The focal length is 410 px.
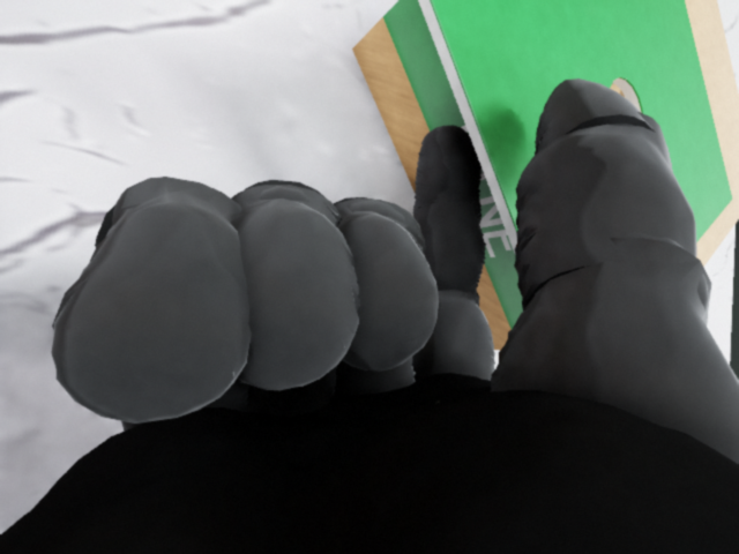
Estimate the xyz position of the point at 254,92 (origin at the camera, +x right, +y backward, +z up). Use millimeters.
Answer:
(-42, -150, 68)

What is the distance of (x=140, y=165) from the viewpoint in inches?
5.08

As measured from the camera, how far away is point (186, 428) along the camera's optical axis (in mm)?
55

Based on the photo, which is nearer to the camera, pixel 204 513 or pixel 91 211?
pixel 204 513

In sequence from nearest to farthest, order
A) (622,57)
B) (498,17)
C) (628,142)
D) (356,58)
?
(628,142), (498,17), (622,57), (356,58)

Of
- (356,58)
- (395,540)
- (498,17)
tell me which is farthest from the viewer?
(356,58)

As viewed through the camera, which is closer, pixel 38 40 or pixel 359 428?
pixel 359 428

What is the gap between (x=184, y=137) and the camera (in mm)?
136

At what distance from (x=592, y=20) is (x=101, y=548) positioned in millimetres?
175

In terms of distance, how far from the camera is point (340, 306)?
48 mm

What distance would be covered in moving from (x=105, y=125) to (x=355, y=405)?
4.47 inches

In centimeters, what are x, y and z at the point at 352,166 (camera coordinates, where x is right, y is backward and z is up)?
(-0.7, -17.0, 4.6)

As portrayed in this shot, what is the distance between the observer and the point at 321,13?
0.166m

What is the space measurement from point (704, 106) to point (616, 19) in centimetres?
7.5

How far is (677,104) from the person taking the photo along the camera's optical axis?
0.166 metres

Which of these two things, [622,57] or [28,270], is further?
[622,57]

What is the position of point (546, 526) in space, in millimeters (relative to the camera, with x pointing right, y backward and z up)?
(11, -25, -15)

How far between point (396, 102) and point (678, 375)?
15.0cm

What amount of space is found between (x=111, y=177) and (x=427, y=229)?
0.099 m

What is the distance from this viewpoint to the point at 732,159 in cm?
20.7

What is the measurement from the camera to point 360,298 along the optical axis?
54 millimetres

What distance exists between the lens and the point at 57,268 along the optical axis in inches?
4.61

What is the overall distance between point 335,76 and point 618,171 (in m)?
0.134
